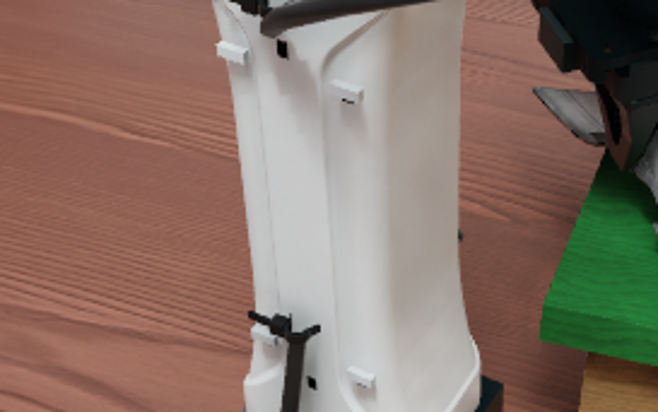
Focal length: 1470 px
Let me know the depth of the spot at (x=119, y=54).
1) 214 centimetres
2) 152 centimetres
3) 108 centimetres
3)
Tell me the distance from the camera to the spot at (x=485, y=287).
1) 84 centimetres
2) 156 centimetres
1)
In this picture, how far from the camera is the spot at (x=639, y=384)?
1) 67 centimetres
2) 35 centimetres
1)
